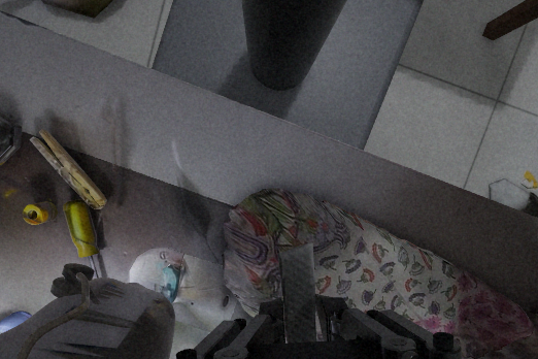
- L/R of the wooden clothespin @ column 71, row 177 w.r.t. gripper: Left
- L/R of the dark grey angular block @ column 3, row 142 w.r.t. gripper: Left
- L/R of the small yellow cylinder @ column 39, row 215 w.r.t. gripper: Left
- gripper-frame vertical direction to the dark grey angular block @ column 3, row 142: Up
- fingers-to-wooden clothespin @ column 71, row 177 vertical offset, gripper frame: 7 cm up
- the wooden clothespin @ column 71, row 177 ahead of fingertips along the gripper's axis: 10 cm
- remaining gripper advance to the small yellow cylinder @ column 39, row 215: 9 cm
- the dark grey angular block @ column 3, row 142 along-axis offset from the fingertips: 10 cm
